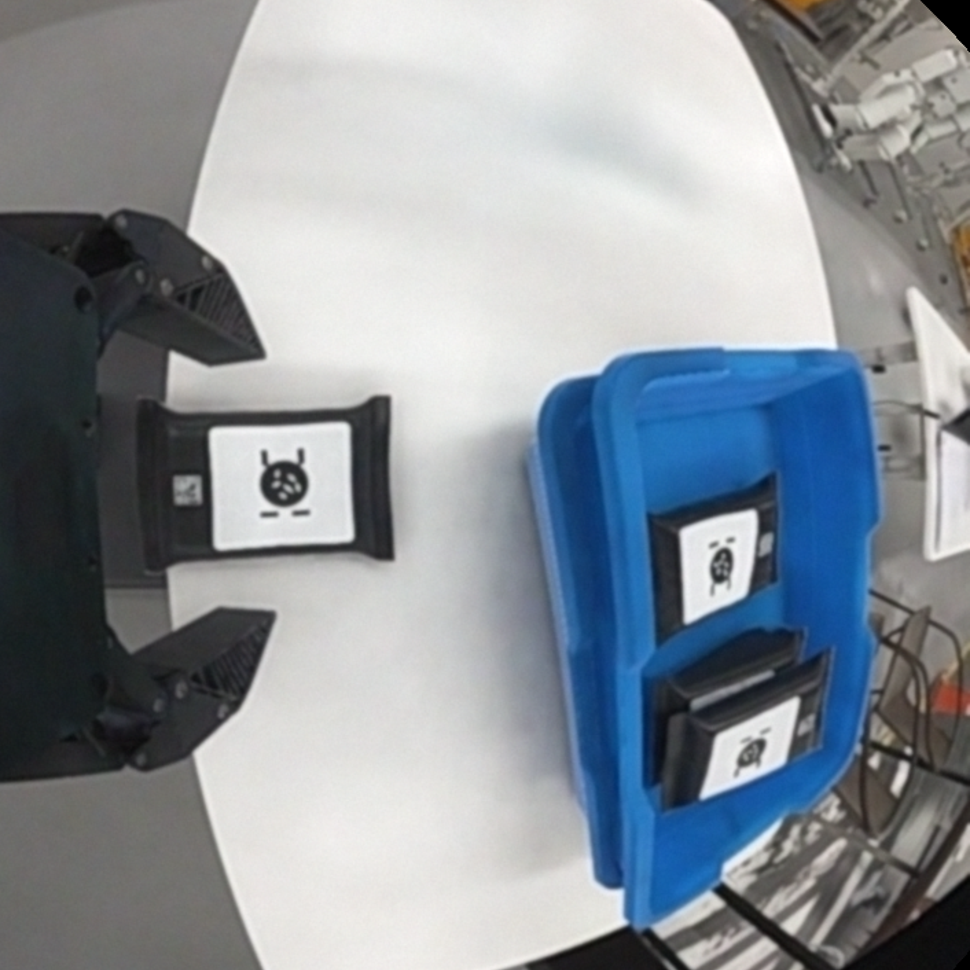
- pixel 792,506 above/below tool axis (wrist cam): 15 mm down
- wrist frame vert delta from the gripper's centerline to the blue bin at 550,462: 9 mm up
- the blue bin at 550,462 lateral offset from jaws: 122 mm right
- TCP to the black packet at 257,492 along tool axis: 7 mm
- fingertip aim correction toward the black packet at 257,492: 6 mm left and 3 mm down
